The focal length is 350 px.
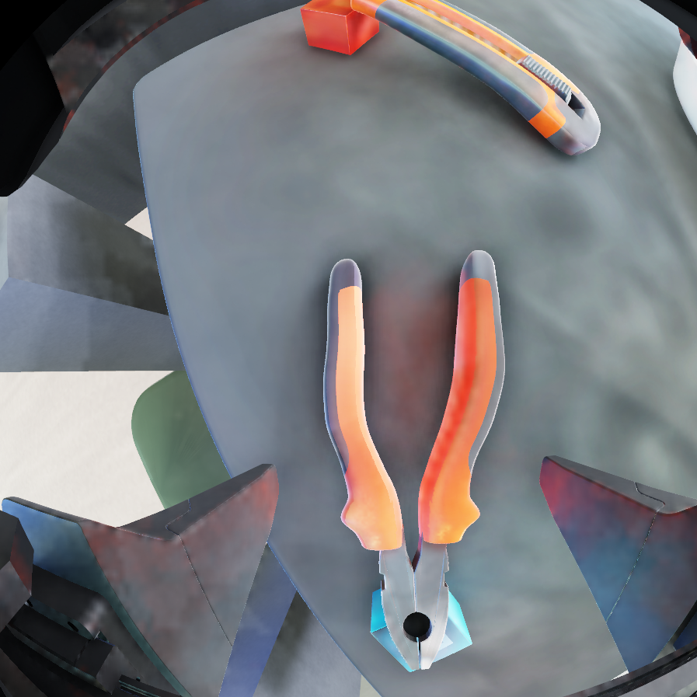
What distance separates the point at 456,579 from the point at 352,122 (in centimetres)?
21.9

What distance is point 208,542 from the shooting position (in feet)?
0.210

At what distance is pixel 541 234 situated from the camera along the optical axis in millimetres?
134

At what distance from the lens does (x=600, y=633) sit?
113 millimetres

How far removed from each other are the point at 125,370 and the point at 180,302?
16.61 inches

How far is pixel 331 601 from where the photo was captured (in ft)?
0.439

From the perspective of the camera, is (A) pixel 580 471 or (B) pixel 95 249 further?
(B) pixel 95 249

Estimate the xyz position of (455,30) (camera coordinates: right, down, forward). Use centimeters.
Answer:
(4.0, -14.8, 11.0)

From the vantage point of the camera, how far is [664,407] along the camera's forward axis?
0.118 m

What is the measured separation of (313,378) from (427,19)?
173mm

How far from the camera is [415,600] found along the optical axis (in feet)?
0.308

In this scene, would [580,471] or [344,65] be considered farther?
[344,65]

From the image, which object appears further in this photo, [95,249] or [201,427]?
[201,427]

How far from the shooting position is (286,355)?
143 mm

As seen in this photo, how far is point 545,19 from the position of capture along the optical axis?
0.463 feet

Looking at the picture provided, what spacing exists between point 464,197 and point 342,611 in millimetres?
198

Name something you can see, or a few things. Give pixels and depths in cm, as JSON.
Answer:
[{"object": "utility knife", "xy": [538, 84], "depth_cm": 11.3}, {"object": "orange pliers", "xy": [413, 615], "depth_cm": 9.6}]

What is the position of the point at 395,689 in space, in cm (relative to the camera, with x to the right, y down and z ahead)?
(1.7, 18.4, 12.6)
